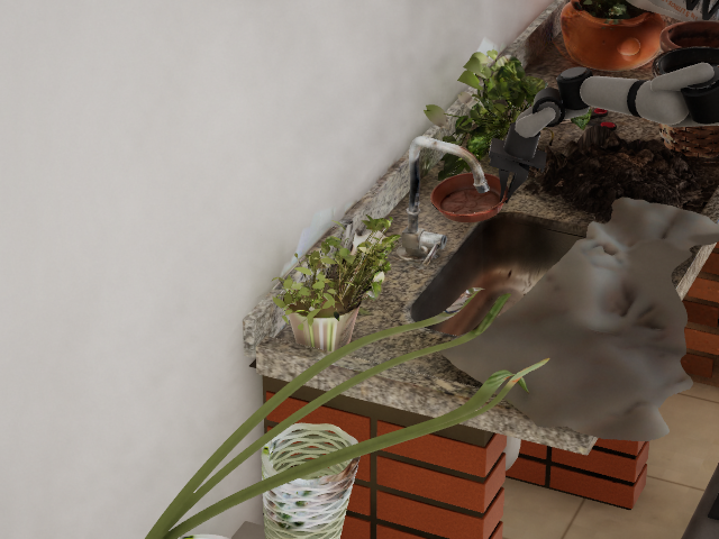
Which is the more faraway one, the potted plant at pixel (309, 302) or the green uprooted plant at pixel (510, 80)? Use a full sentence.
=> Depth comparison of the potted plant at pixel (309, 302) and the green uprooted plant at pixel (510, 80): the farther is the green uprooted plant.
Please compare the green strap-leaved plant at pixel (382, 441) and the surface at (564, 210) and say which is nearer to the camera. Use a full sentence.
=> In this photo, of the green strap-leaved plant at pixel (382, 441) and the surface at (564, 210), the one closer to the camera is the green strap-leaved plant at pixel (382, 441).
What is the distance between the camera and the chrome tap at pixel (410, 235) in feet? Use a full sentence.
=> The camera is separated from the chrome tap at pixel (410, 235) by 11.1 feet.
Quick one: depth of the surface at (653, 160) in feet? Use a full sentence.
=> The surface at (653, 160) has a depth from the camera of 11.9 feet.
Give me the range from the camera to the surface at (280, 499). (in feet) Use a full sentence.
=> Measured from the camera, the surface at (280, 499) is 9.8 feet away.
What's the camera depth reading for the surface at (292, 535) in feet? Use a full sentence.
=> Judging by eye, the surface at (292, 535) is 9.9 feet from the camera.
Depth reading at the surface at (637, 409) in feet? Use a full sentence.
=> Seen from the camera, the surface at (637, 409) lies at a depth of 9.6 feet.
